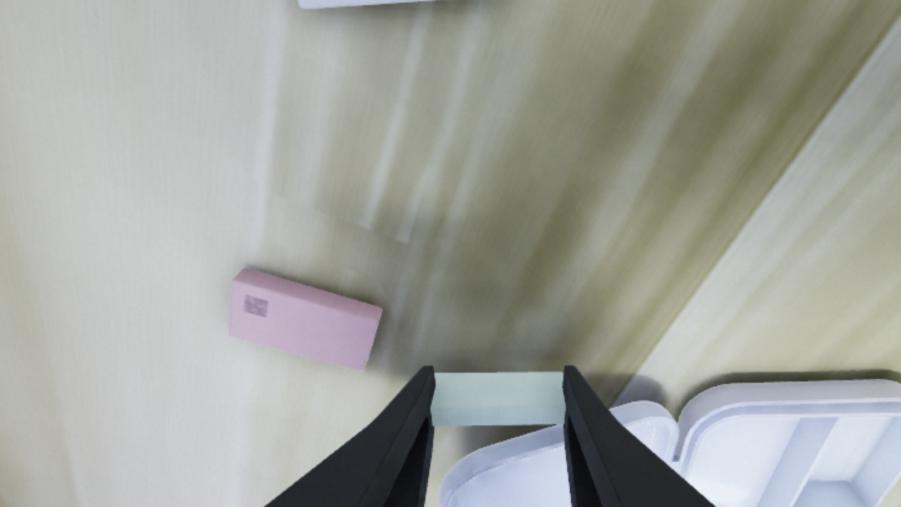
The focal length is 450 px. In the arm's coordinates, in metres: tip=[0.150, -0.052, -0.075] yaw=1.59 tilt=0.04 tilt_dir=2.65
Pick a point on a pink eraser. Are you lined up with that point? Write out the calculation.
Pink eraser: pixel (291, 314)
Where the gripper would land: (499, 331)
Gap right in the image ≈ -0.065 m
Gap up in the image ≈ 0.014 m
Image right, in the arm's axes = (cos(yaw), sin(yaw)) = (cos(1.59), sin(1.59)) = (-0.019, 1.000)
Image up, in the arm's axes = (-sin(yaw), cos(yaw)) = (-1.000, -0.019)
Move = gap right × image right + gap up × image up = -0.065 × (-0.019, 1.000) + 0.014 × (-1.000, -0.019) = (-0.013, -0.065) m
Target = tip + move = (0.150, -0.052) + (-0.013, -0.065) = (0.137, -0.117) m
Distance to move = √((-0.013)² + (-0.065)²) = 0.066 m
Lined up (within 0.02 m)? 0.066 ≥ 0.02, so no
